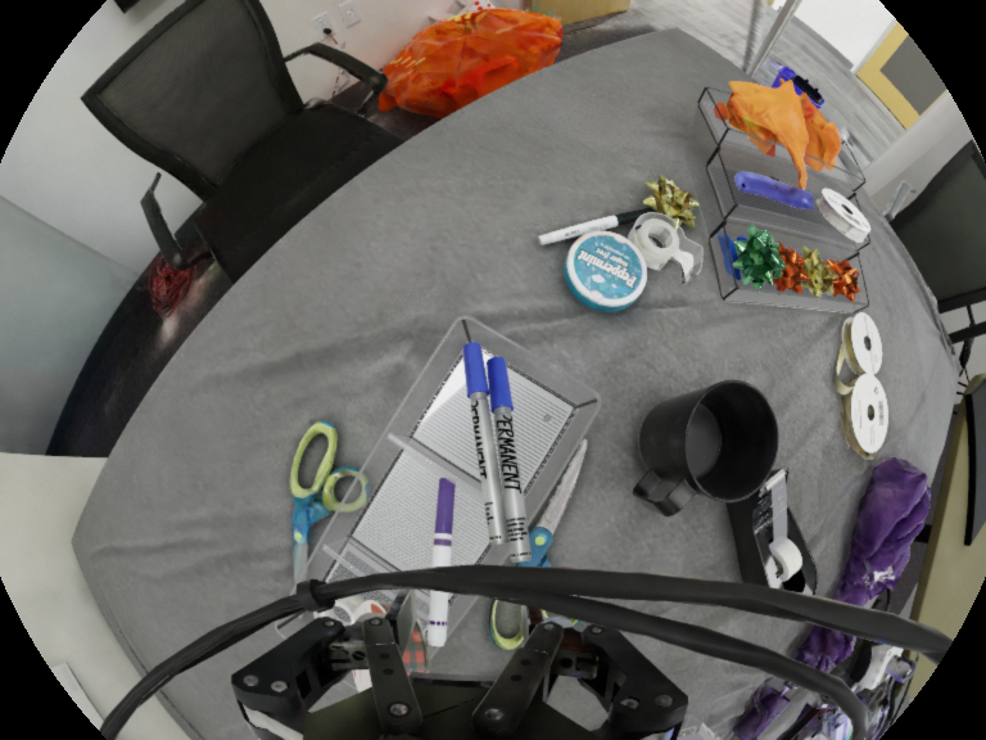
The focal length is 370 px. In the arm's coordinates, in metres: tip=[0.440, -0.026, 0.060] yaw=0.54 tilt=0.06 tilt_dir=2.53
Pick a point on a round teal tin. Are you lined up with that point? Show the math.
Round teal tin: at (604, 266)
Going straight down, the gripper lands at: (482, 536)
Offset right in the image: about 0.112 m
Offset up in the image: about 0.238 m
Image right, in the arm's axes = (cos(yaw), sin(yaw)) = (cos(0.54), sin(0.54)) = (0.858, 0.514)
Image up, in the arm's axes = (-sin(yaw), cos(yaw)) = (-0.514, 0.858)
Move = offset right * image right + offset up * image up = 0.112 * (0.858, 0.514) + 0.238 * (-0.514, 0.858) = (-0.026, 0.262) m
Goal = tip + move = (0.440, -0.026) + (-0.026, 0.262) = (0.414, 0.236) m
Distance to move = sqrt((-0.026)^2 + 0.262^2) = 0.263 m
Lined up (within 0.02 m)? 0.263 >= 0.02, so no
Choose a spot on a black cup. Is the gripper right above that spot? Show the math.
Black cup: at (704, 447)
Going straight down, the gripper lands at: (482, 536)
Offset right in the image: about 0.191 m
Offset up in the image: about 0.071 m
Image right, in the arm's axes = (cos(yaw), sin(yaw)) = (cos(0.54), sin(0.54)) = (0.858, 0.514)
Image up, in the arm's axes = (-sin(yaw), cos(yaw)) = (-0.514, 0.858)
Move = offset right * image right + offset up * image up = 0.191 * (0.858, 0.514) + 0.071 * (-0.514, 0.858) = (0.127, 0.159) m
Goal = tip + move = (0.440, -0.026) + (0.127, 0.159) = (0.567, 0.133) m
Distance to move = sqrt(0.127^2 + 0.159^2) = 0.203 m
Lined up (within 0.02 m)? 0.203 >= 0.02, so no
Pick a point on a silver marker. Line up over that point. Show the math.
Silver marker: at (494, 481)
Going straight down, the gripper lands at: (482, 536)
Offset right in the image: about 0.012 m
Offset up in the image: about 0.056 m
Image right, in the arm's axes = (cos(yaw), sin(yaw)) = (cos(0.54), sin(0.54)) = (0.858, 0.514)
Image up, in the arm's axes = (-sin(yaw), cos(yaw)) = (-0.514, 0.858)
Move = offset right * image right + offset up * image up = 0.012 * (0.858, 0.514) + 0.056 * (-0.514, 0.858) = (-0.018, 0.054) m
Goal = tip + move = (0.440, -0.026) + (-0.018, 0.054) = (0.422, 0.028) m
Distance to move = sqrt((-0.018)^2 + 0.054^2) = 0.057 m
Lined up before moving (within 0.02 m)? 0.057 >= 0.02, so no
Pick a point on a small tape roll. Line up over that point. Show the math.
Small tape roll: at (650, 225)
Going straight down, the gripper lands at: (482, 536)
Offset right in the image: about 0.167 m
Offset up in the image: about 0.287 m
Image right, in the arm's axes = (cos(yaw), sin(yaw)) = (cos(0.54), sin(0.54)) = (0.858, 0.514)
Image up, in the arm's axes = (-sin(yaw), cos(yaw)) = (-0.514, 0.858)
Move = offset right * image right + offset up * image up = 0.167 * (0.858, 0.514) + 0.287 * (-0.514, 0.858) = (-0.004, 0.332) m
Goal = tip + move = (0.440, -0.026) + (-0.004, 0.332) = (0.436, 0.306) m
Distance to move = sqrt((-0.004)^2 + 0.332^2) = 0.332 m
Lined up before moving (within 0.02 m)? 0.332 >= 0.02, so no
